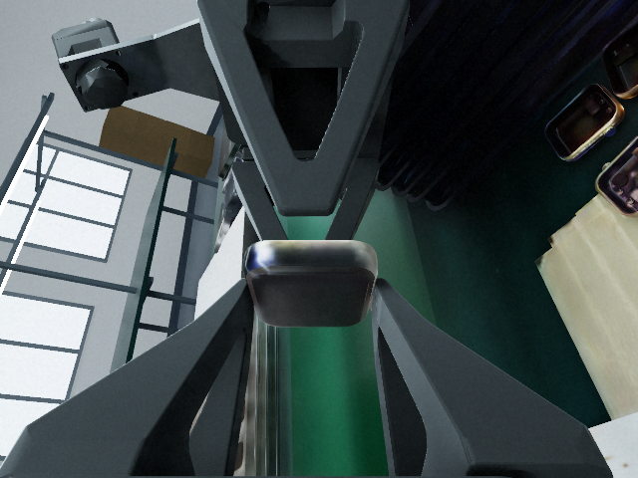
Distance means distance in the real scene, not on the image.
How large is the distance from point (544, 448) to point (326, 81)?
174 mm

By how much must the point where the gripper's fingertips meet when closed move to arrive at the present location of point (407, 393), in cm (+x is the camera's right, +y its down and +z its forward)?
(2.5, 2.3, -2.0)

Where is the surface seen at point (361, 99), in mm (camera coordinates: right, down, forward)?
(12, -41, 134)

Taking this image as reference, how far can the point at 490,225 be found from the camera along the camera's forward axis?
362 millimetres

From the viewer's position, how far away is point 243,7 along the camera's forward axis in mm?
139

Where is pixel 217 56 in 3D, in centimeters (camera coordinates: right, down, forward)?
(-3.0, -5.5, 13.7)

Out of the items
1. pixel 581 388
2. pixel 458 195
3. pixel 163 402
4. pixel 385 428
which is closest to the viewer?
pixel 163 402

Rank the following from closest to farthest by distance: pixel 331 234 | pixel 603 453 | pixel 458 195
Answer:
1. pixel 331 234
2. pixel 603 453
3. pixel 458 195

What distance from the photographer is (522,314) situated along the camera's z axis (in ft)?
1.031

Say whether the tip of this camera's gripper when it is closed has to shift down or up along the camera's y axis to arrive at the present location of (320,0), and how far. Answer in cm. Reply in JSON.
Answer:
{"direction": "up", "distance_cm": 9.3}

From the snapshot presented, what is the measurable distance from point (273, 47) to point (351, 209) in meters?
0.074

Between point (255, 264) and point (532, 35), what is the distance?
0.910ft

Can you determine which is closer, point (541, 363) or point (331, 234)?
point (331, 234)

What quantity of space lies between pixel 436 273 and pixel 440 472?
1.132 ft

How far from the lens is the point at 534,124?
1.140 ft

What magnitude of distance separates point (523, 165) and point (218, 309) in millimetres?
307

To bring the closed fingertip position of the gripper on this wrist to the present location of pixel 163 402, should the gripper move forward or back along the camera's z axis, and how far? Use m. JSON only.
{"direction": "back", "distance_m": 0.068}

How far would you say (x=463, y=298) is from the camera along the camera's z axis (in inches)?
14.53

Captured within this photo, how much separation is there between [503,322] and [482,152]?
0.467 ft

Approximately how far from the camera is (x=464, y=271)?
37.6 cm

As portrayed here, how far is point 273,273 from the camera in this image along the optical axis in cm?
12.0

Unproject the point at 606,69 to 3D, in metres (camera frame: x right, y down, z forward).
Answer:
(0.184, -0.109, 0.292)

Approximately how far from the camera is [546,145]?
0.332 meters

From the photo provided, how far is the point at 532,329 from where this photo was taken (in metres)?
0.304

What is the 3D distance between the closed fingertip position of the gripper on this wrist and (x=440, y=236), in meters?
0.299

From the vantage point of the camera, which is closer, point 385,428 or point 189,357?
point 189,357

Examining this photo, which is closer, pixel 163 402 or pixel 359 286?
pixel 163 402
